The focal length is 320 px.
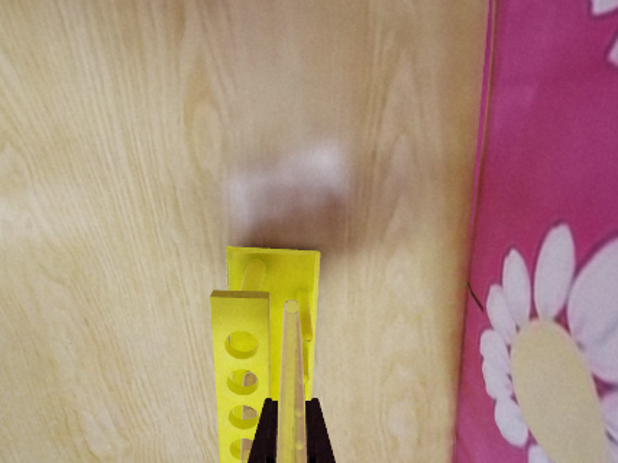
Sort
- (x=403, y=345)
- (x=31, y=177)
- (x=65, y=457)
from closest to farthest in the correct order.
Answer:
(x=31, y=177)
(x=403, y=345)
(x=65, y=457)

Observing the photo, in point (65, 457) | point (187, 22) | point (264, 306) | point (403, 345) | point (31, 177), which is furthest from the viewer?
point (65, 457)

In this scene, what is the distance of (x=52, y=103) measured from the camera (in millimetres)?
245

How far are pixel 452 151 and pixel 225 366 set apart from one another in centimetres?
24.5

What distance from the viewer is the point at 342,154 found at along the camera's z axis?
0.881 feet

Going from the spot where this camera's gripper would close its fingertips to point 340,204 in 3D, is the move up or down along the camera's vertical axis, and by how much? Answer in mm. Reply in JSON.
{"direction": "up", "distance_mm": 123}

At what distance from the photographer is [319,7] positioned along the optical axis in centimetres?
23.6

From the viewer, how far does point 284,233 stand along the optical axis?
28.7cm

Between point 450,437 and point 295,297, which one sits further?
point 450,437

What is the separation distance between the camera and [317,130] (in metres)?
0.262

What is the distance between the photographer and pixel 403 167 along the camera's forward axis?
27.4 cm

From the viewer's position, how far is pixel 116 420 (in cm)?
34.2

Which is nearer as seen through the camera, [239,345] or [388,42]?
[388,42]

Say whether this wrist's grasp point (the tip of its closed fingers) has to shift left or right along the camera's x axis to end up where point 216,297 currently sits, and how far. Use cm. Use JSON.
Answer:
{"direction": "left", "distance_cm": 5.1}

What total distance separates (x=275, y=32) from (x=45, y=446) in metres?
0.491

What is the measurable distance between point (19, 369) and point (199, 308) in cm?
20.5

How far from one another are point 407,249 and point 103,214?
0.273 m

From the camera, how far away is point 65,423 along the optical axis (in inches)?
13.41

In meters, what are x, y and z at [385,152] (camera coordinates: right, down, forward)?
(0.063, -0.065, 0.270)

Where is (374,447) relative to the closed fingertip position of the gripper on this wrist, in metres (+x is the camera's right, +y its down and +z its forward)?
(0.082, 0.145, 0.198)

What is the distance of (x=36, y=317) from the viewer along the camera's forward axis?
30.1 centimetres

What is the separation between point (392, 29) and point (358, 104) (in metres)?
0.057

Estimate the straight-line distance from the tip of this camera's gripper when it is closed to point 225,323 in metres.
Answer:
0.074

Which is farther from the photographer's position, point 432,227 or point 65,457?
point 65,457

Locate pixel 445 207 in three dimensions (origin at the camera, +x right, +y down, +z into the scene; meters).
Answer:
(0.118, -0.021, 0.287)

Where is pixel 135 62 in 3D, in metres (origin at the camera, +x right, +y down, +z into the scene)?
(-0.133, -0.129, 0.240)

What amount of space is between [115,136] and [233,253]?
0.136 meters
